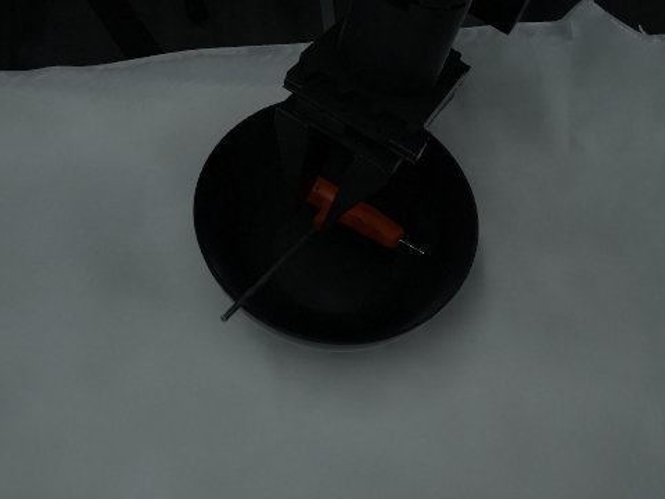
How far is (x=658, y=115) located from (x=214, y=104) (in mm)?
314

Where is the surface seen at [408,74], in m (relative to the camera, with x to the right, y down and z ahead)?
(0.038, -0.088, 0.345)

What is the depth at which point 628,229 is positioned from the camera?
1.544ft

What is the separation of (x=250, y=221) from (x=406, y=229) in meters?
0.107

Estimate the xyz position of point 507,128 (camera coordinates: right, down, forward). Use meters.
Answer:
(0.124, -0.086, 0.484)

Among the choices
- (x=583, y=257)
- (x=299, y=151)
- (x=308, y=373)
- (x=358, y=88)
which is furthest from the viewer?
(x=583, y=257)

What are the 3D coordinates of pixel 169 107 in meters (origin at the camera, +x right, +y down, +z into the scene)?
(-0.113, -0.099, 0.490)

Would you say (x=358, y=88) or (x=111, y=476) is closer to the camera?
(x=358, y=88)

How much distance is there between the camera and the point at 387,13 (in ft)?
1.056

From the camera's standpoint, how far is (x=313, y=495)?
40.4 cm

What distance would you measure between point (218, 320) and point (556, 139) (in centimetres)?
26.3

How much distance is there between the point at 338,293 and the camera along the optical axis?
1.505 ft

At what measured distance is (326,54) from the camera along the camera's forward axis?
0.364 metres

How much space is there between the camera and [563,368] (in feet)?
1.465

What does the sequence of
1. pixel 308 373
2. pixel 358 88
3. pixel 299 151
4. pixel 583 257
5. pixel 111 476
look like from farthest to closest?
pixel 583 257 → pixel 308 373 → pixel 111 476 → pixel 299 151 → pixel 358 88

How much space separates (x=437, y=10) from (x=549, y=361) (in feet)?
0.803

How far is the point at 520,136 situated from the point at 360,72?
17.6cm

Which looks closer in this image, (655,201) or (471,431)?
(471,431)

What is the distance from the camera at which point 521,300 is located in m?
0.464

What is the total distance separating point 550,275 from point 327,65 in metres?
0.224

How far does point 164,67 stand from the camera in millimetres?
496

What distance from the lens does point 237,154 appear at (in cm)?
44.2

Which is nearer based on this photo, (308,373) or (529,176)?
(308,373)
